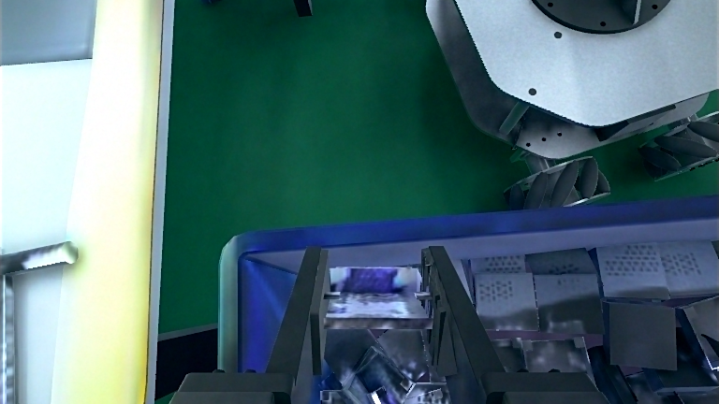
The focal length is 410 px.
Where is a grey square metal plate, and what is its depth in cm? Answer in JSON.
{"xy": [654, 336], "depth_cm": 28.2}
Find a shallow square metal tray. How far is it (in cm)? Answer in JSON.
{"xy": [360, 307], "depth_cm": 17.1}
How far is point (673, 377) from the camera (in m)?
0.280
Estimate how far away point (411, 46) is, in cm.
101.5
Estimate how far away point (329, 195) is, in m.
0.948
